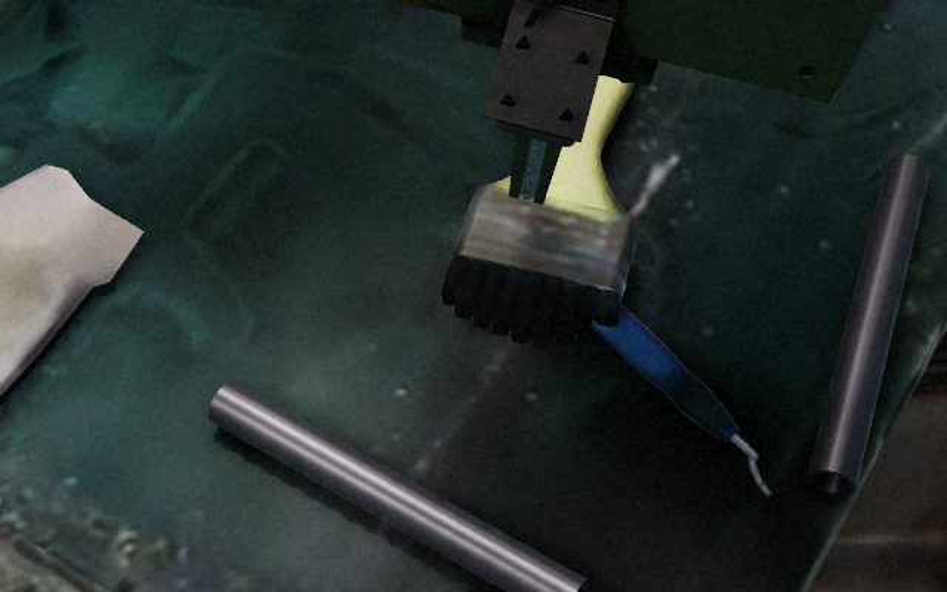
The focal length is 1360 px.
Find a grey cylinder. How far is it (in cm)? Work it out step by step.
Pixel: (540, 576)
Endpoints: (384, 520), (407, 479)
Size in pixels = sqrt((407 - 384)**2 + (520 - 479)**2) = 47 px
True size ~ 1.5 cm
Distance from the camera = focal length * true size / size in pixels = 1360 * 1.5 / 47 = 43.4 cm
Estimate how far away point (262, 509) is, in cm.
45.3
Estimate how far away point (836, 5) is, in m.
0.34
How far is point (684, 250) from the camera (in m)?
0.51
